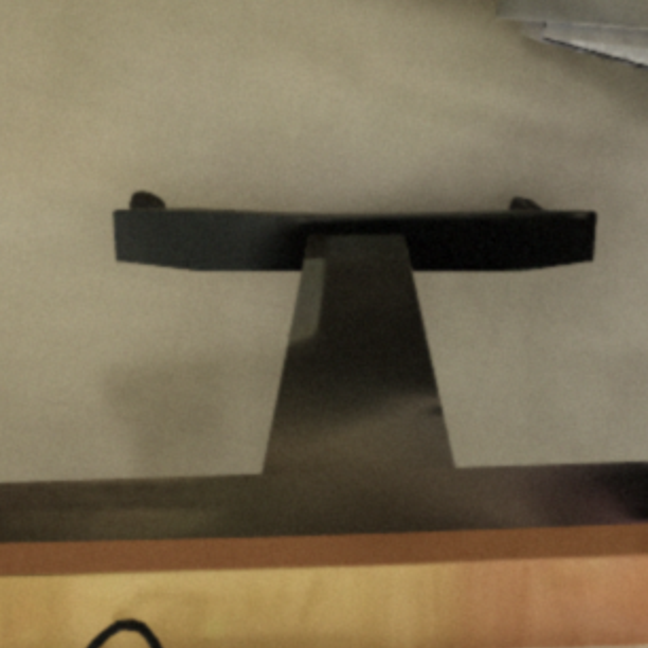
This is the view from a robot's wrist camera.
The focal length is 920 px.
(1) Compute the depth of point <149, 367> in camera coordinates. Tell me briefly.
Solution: Point <149, 367> sits about 1.40 metres away.
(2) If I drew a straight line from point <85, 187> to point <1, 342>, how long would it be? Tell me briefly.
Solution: ~0.27 metres
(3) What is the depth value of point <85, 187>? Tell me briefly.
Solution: It's about 1.31 metres away.
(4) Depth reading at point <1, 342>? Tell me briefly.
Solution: The camera is 1.40 metres from point <1, 342>.
